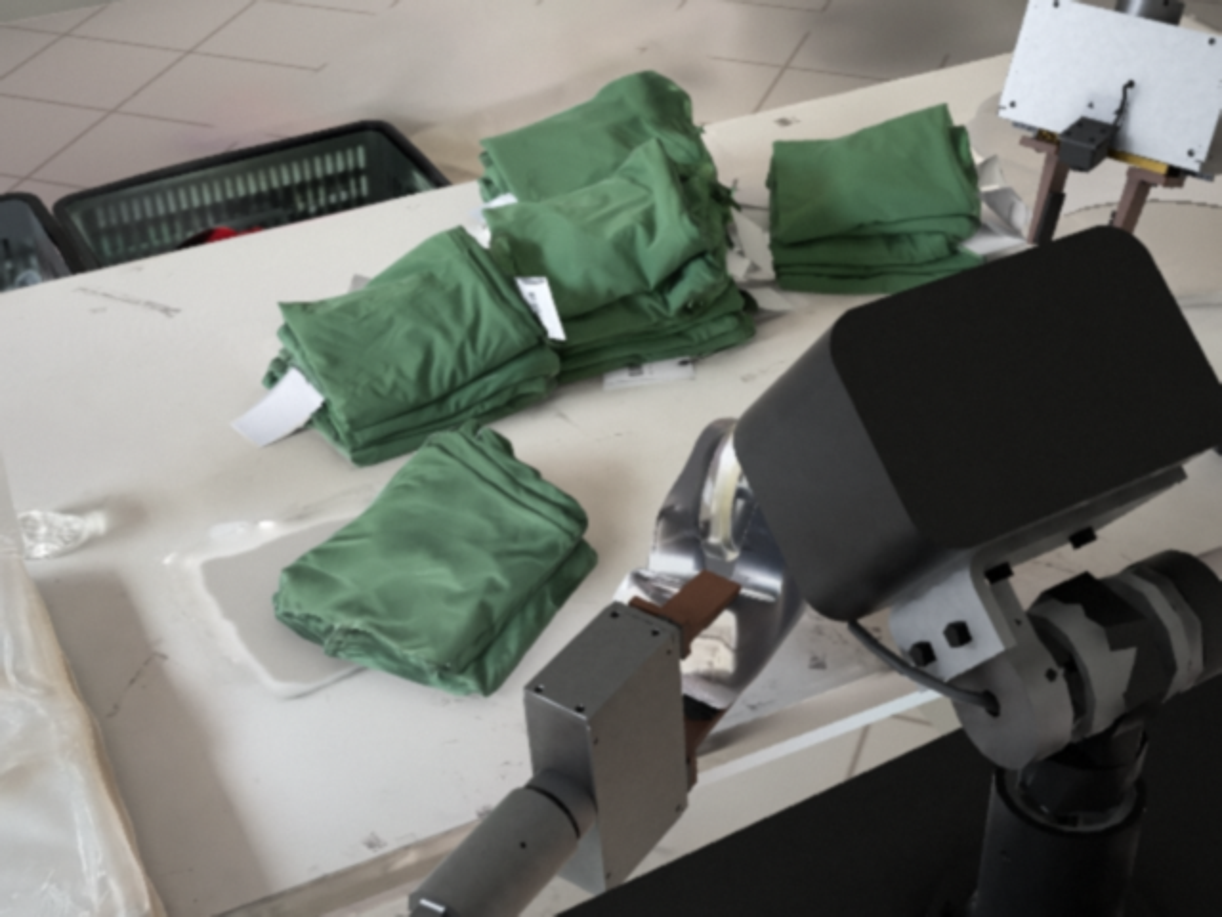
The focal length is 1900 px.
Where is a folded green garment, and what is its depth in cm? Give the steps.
Pixel: (430, 341)
Edges: (309, 374), (532, 277)
Size in the image = √((532 - 309)² + (374 - 277)²) = 243 px
Real size ≈ 19.2 cm
Distance from the camera = focal length × real size / size in the image = 1900 × 19.2 / 243 = 150.1 cm
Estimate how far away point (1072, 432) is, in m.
0.497
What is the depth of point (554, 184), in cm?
166.9
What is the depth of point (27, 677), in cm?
120.3
